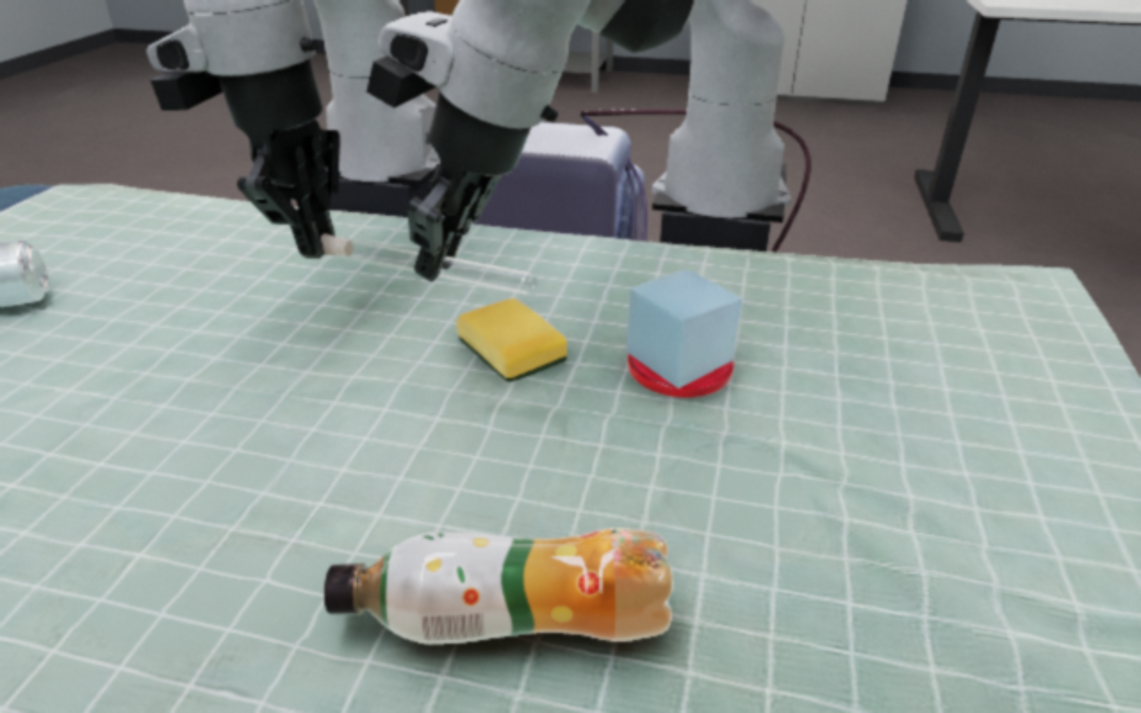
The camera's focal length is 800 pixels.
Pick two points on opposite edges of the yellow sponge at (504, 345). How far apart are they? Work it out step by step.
True size ≈ 7.1 cm
Edges: (487, 365), (535, 312)
Size in pixels = sqrt((535 - 487)^2 + (365 - 312)^2) = 72 px
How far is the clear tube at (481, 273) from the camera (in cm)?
73.3
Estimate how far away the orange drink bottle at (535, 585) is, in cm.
47.5
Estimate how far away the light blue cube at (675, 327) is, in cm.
71.3
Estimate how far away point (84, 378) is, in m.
0.726
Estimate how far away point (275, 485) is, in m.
0.610
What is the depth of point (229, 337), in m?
0.783
